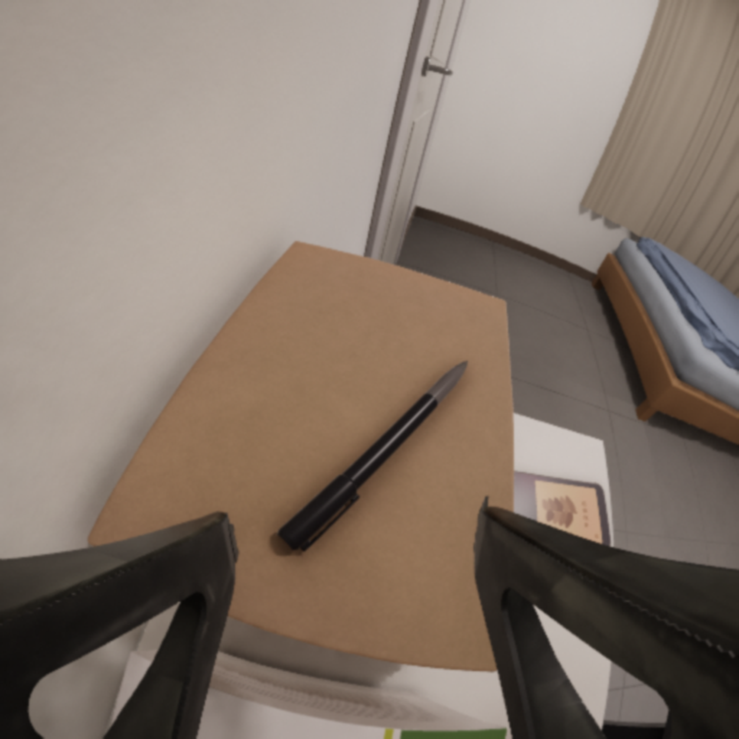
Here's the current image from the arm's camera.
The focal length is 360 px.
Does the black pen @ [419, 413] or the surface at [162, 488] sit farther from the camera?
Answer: the black pen @ [419, 413]
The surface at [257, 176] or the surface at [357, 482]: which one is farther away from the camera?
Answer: the surface at [257, 176]
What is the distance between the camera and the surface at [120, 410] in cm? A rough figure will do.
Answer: about 14 centimetres
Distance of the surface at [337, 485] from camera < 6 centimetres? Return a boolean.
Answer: false
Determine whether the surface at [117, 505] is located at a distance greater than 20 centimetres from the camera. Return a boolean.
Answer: false
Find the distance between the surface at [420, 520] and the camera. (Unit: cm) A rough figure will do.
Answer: about 15 centimetres
